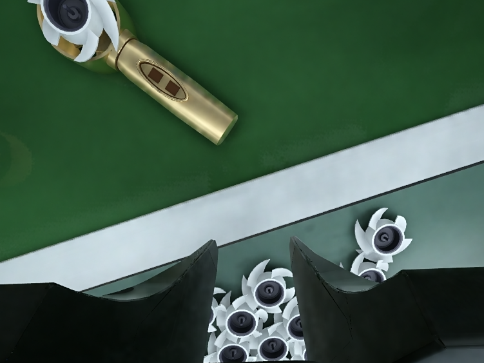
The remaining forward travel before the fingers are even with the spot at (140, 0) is 13.1 cm.
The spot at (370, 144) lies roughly 11.7 cm from the fingertips.
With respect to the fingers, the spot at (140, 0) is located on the left.
